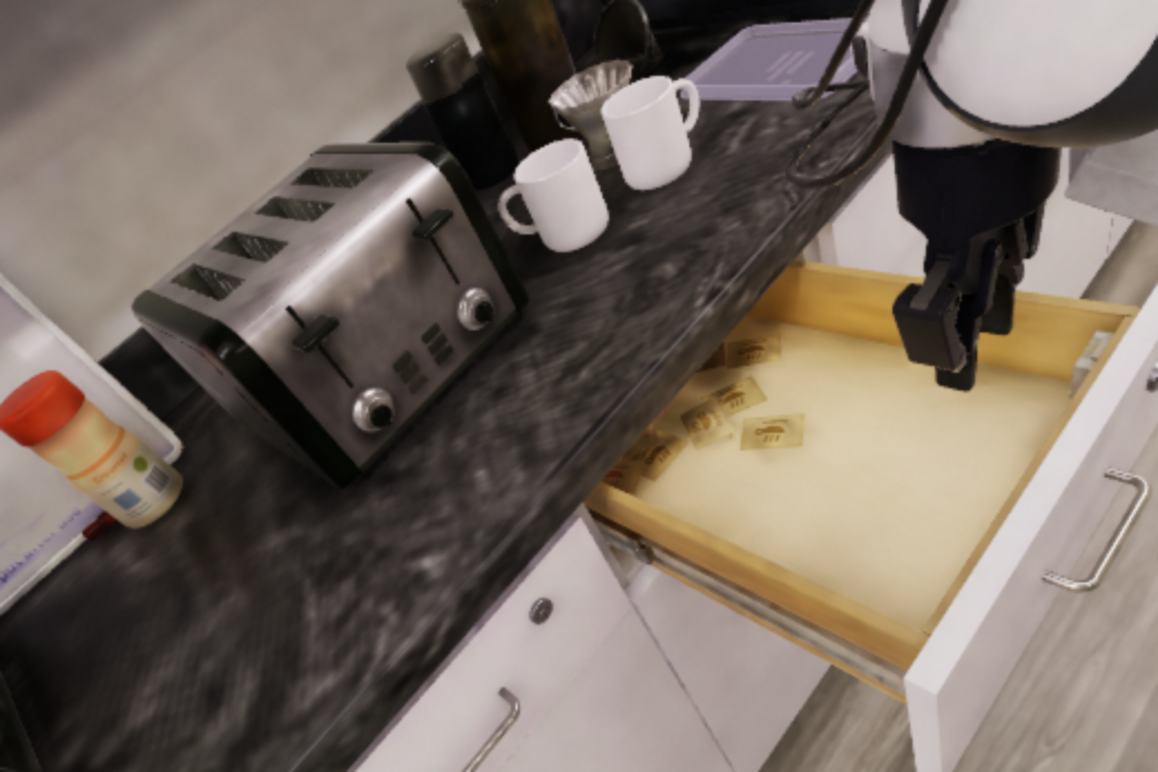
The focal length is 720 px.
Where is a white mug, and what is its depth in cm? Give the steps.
Position in the image: (570, 190)
Endpoints: (531, 154), (569, 251)
Apparent size = √((569 - 531)² + (251 - 154)²) = 104 px
Real size ≈ 11.2 cm
Distance from the camera = focal length · real size / apparent size = 720 · 11.2 / 104 = 77.5 cm
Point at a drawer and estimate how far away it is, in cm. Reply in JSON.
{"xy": [956, 587], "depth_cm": 46.8}
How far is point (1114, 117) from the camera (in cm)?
21.1
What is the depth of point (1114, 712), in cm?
105.3
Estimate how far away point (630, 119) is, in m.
0.74
